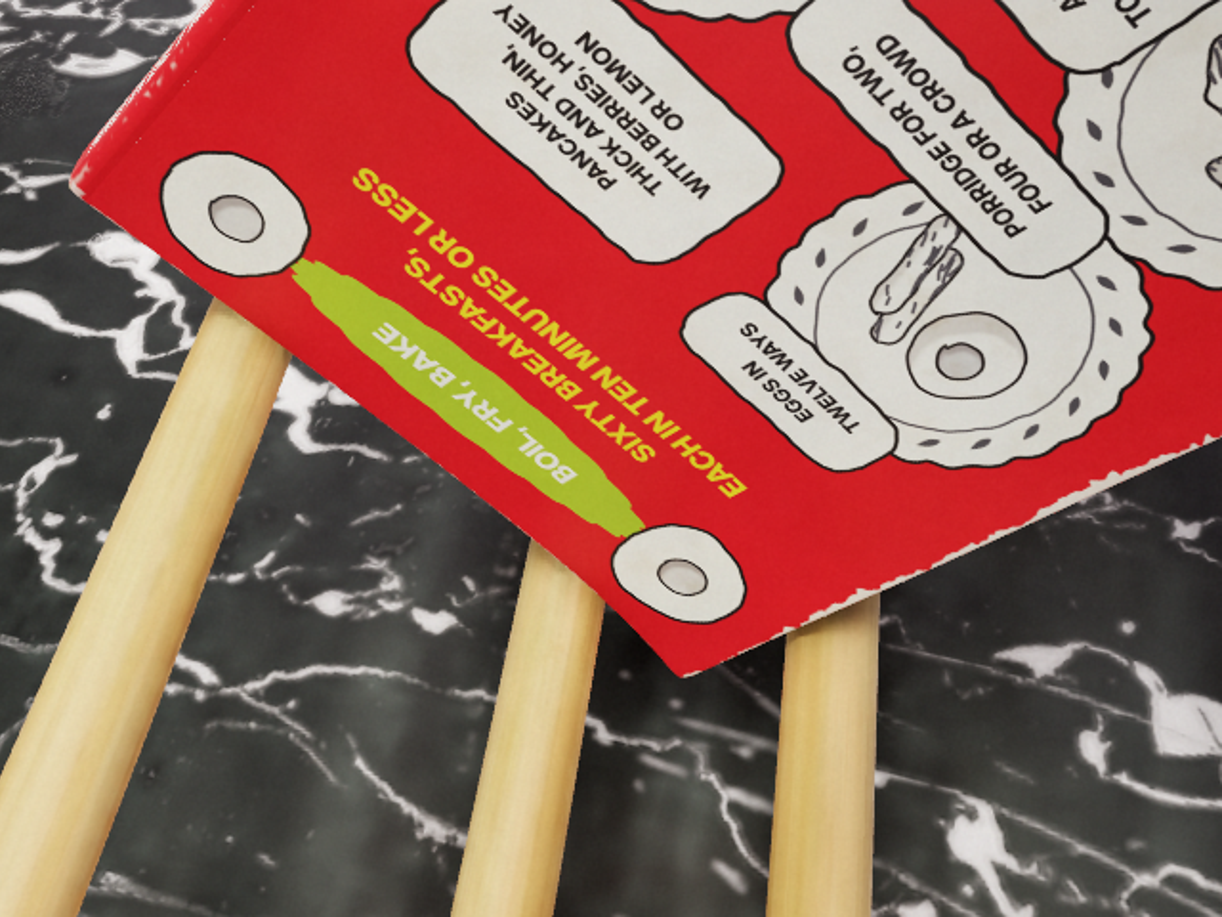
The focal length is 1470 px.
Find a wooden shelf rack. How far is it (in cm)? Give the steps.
Pixel: (132, 598)
Endpoints: (76, 606), (177, 651)
Size in pixels = √((177 − 76)² + (651 − 606)²) = 111 px
Physical size ≈ 1.4 cm
Depth = focal length × physical size / size in pixels = 1470 × 1.4 / 111 = 18.5 cm
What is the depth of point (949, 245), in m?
0.183
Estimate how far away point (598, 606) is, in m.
0.249
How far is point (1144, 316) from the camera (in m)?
0.182
